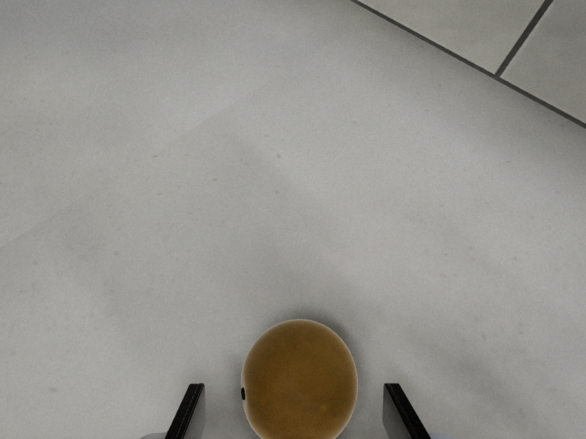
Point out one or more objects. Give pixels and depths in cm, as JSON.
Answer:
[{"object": "orange fruit", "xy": [288, 374], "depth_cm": 13.9}]

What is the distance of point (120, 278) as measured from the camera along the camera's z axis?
218mm

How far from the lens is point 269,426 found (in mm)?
138

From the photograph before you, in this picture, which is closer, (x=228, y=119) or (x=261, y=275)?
(x=261, y=275)

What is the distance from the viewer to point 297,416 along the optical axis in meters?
0.134

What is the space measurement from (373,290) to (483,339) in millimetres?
74

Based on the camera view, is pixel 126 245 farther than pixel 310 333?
Yes

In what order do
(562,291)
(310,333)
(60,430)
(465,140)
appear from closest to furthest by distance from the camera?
(310,333) → (60,430) → (562,291) → (465,140)

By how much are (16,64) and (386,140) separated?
0.392m

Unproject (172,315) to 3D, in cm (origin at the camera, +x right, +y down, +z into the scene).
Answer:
(-8.1, 6.5, 20.7)

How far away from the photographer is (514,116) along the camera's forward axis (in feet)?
0.976

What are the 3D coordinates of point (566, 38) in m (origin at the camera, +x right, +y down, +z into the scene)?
(0.224, -0.149, 0.261)

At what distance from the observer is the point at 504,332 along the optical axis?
0.680ft

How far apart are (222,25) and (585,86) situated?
35.9 cm

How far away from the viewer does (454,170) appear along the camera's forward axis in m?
0.267

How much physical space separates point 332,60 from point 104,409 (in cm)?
35.5

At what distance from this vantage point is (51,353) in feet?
0.638

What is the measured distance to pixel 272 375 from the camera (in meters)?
0.141
